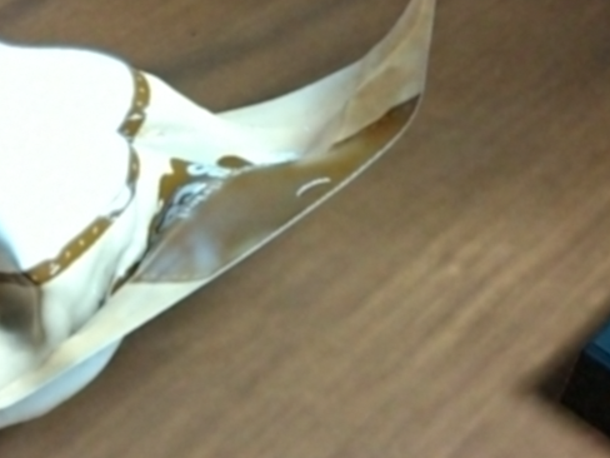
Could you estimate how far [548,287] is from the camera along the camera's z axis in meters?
0.310

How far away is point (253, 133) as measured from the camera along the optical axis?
11.68 inches

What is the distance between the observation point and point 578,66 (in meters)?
0.372

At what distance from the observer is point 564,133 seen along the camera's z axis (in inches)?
13.82

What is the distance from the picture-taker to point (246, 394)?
276 millimetres

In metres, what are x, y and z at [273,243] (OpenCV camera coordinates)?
(-0.008, 0.004, 0.309)

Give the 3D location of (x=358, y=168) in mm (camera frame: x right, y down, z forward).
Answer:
(10, -11, 235)

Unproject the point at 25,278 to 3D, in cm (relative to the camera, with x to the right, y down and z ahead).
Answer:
(-5.3, 0.9, 24.0)

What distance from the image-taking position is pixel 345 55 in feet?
1.195

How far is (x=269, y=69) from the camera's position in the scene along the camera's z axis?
0.356 meters

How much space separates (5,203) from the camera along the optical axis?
0.793 ft

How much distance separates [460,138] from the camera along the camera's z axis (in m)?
0.345

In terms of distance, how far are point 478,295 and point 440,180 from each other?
40 millimetres

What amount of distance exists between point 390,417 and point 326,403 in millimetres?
14

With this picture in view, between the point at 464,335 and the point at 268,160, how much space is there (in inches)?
2.39
